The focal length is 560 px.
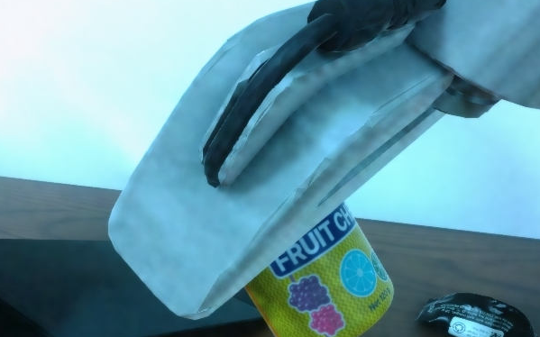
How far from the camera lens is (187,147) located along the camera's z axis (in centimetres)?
11.8

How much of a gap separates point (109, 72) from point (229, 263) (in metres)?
0.626

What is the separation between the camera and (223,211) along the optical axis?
0.385 ft

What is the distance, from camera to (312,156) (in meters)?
0.107

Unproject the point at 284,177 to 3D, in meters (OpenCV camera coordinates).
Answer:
(0.003, 0.002, 0.109)

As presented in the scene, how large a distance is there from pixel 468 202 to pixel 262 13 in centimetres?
30.6

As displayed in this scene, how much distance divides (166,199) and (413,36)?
7.0 centimetres

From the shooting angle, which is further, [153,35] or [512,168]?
[153,35]

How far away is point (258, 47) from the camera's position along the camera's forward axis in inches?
4.41

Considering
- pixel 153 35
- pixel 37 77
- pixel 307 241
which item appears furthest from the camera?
pixel 37 77

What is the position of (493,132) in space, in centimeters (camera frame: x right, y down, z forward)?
(23.0, -3.7, 59.0)

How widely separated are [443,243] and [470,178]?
106mm

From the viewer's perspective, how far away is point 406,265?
0.506 metres

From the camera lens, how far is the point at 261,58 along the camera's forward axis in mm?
94

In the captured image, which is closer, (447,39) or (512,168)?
(447,39)

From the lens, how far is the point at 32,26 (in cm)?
70.9

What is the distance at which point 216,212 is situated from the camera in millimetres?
118

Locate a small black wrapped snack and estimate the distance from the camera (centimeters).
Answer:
(480,321), 40.2 centimeters
